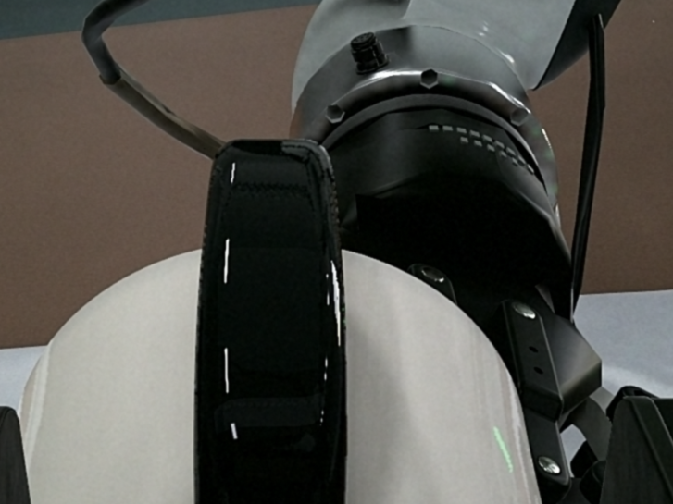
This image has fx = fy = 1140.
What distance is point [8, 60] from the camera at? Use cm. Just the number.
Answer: 135.4
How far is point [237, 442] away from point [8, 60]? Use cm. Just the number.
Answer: 131.7
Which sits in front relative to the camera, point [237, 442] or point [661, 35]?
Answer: point [237, 442]
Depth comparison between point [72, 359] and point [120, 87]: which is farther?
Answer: point [120, 87]
